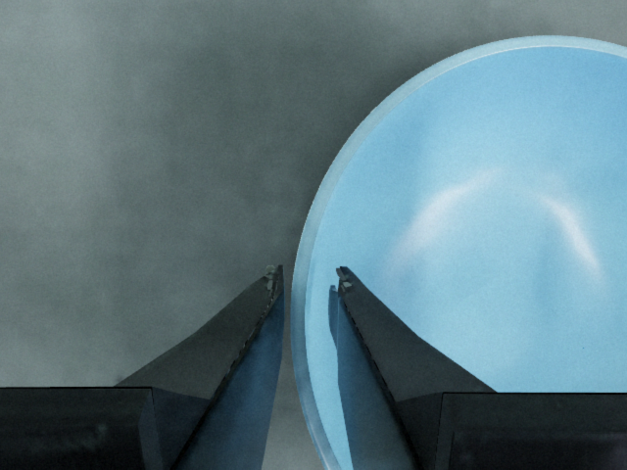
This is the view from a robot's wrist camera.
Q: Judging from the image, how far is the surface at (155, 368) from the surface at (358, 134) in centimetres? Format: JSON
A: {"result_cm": 6.7}
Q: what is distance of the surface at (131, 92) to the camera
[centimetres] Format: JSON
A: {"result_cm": 18.0}
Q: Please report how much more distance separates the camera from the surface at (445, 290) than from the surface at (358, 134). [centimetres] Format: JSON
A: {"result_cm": 5.4}
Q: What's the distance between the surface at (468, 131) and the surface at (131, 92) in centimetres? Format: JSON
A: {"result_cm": 10.1}
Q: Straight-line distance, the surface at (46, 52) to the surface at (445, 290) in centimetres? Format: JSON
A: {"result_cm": 14.0}
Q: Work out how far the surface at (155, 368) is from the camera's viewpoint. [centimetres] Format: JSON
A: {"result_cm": 8.8}
